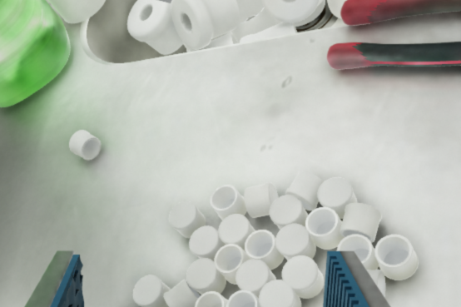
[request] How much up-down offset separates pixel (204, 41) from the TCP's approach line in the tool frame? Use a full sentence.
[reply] Aligning the fingers with pixel (204, 41), as seen in the wrist camera, takes a vertical move of 4 centimetres up.
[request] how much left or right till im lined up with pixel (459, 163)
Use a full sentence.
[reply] In the left-right direction, pixel (459, 163) is displaced from the claw by 15 centimetres to the right.
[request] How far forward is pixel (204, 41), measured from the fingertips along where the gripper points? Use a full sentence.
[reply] To be level with pixel (204, 41), the gripper must still advance 43 centimetres.
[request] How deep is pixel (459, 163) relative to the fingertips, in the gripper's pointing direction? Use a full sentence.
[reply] In the gripper's forward direction, the gap from the tips to pixel (459, 163) measures 15 centimetres.
